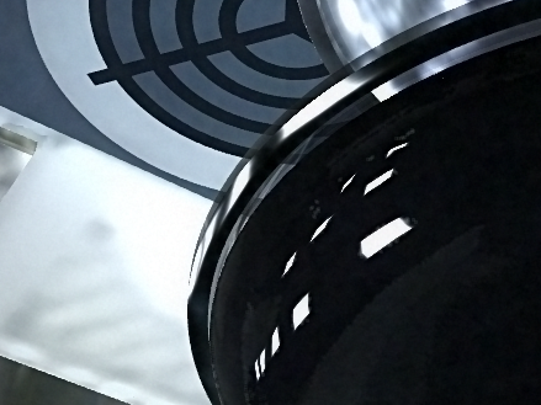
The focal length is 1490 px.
Order the surface at (333,241) and the surface at (255,10) by distance to the camera: which is closest? the surface at (333,241)
What distance separates the surface at (201,79) from the camera? In millimeters, please. 346 millimeters
how far between the surface at (312,31) and the surface at (333,241)
In millimeters, please. 104 millimeters
